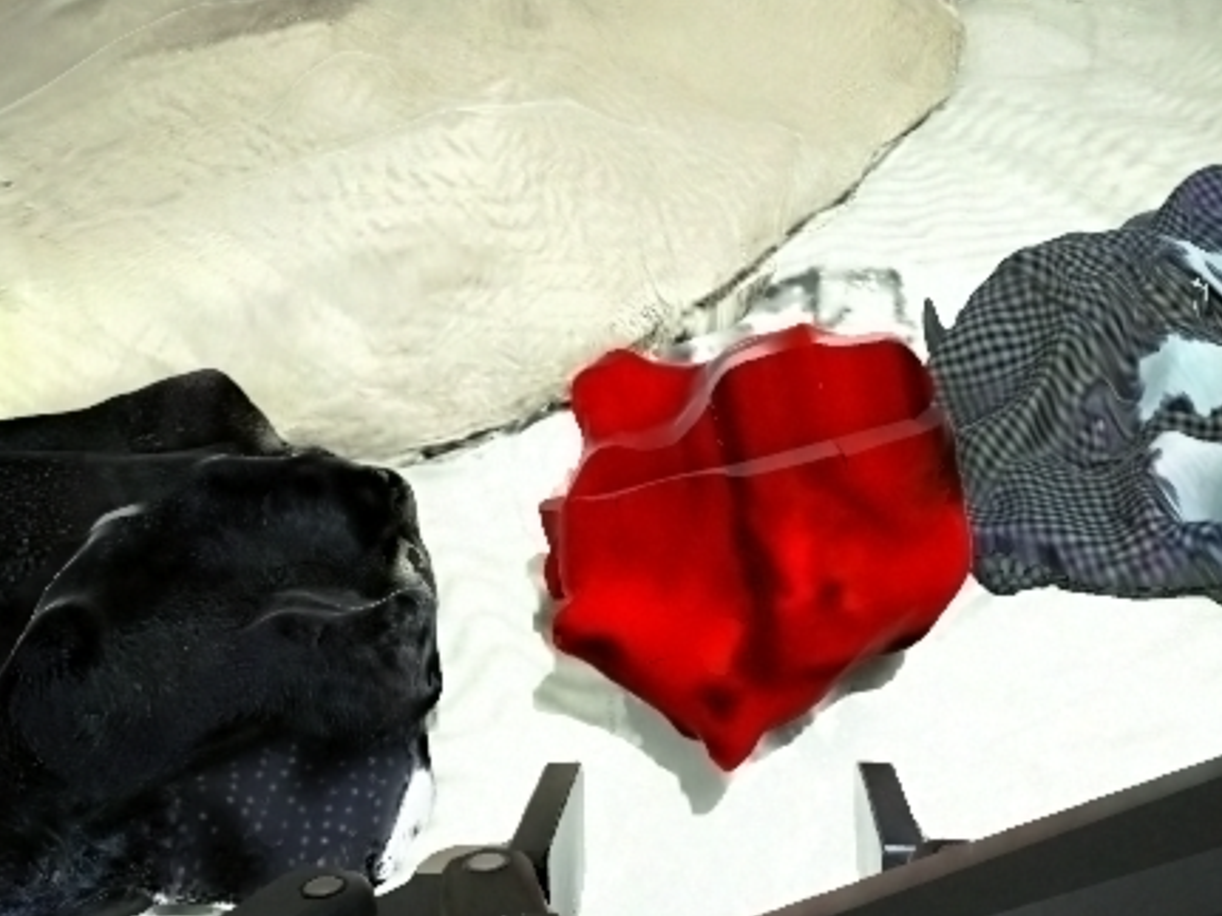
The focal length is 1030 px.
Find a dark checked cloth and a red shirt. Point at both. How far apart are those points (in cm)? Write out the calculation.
Dark checked cloth: at (1206, 389), depth ≈ 51.8 cm
Red shirt: at (721, 486), depth ≈ 39.6 cm
Difference in the image plane ≈ 24.9 cm
Depth difference = 51.8 - 39.6 = 12.2 cm
Total distance = √(difference in the image plane² + depth difference²) = √(24.9² + 12.2²) = 27.7 cm
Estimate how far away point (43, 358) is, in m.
0.51
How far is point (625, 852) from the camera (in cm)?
40.5
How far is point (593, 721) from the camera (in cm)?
44.4
